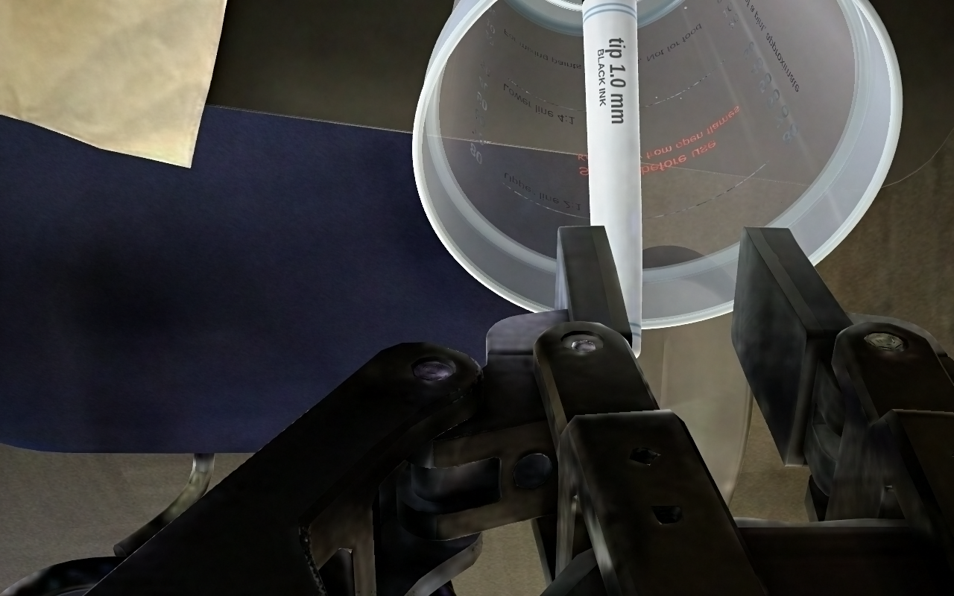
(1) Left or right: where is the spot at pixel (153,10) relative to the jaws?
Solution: Left
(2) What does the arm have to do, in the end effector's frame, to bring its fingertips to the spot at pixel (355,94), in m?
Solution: Left: 0.068 m, then down: 0.016 m, then forward: 0.158 m
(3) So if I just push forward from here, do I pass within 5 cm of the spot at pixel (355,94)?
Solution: Nope
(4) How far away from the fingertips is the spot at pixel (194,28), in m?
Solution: 0.183 m
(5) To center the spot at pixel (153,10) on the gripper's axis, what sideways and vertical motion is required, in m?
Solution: Left: 0.122 m, then up: 0.013 m
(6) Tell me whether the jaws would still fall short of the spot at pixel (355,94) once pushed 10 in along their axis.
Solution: Nope
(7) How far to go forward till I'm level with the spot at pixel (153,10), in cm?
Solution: 14.5 cm
